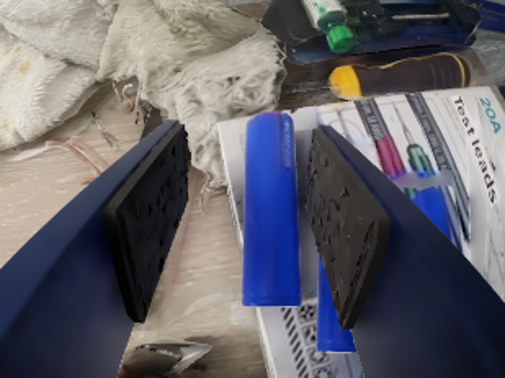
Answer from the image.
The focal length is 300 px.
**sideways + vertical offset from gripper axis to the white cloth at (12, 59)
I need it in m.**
0.146 meters to the left, then 0.043 meters up.

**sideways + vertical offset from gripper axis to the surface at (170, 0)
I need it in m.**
0.035 meters to the left, then 0.058 meters up.

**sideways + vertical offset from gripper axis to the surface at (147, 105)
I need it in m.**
0.053 meters to the left, then 0.007 meters up.

